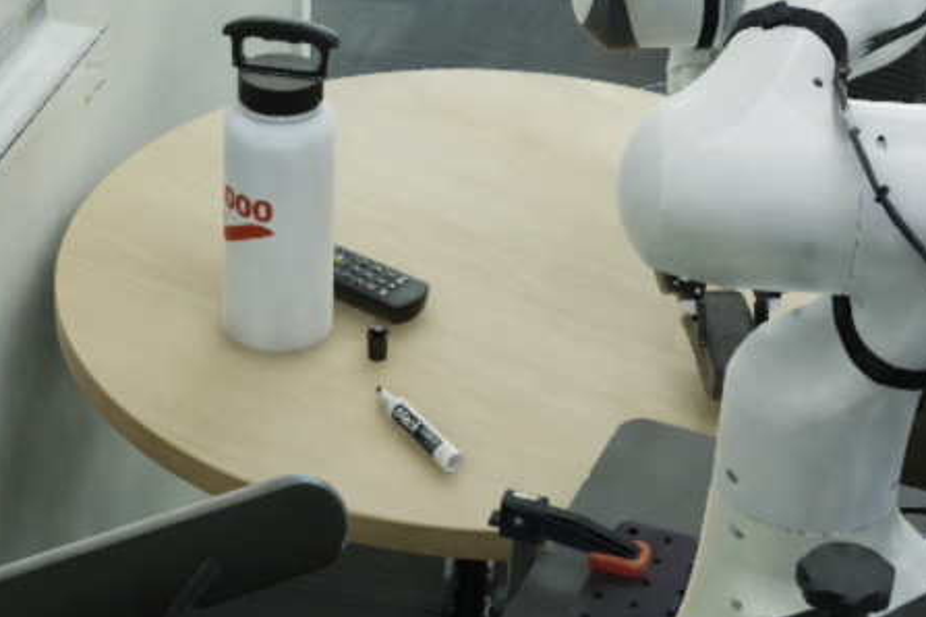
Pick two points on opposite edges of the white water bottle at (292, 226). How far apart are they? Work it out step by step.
Real size ≈ 8.9 cm
Endpoints: (224, 226), (335, 226)
Size in the image = 335 - 224 = 111 px
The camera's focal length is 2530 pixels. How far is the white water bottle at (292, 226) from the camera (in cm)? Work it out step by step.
Distance from the camera = focal length * real size / size in the image = 2530 * 8.9 / 111 = 202.9 cm
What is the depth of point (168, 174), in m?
2.32
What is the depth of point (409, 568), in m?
2.92
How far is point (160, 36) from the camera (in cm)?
247.6
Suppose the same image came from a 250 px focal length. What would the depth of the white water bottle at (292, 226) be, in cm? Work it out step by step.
Distance from the camera = focal length * real size / size in the image = 250 * 8.9 / 111 = 20.0 cm
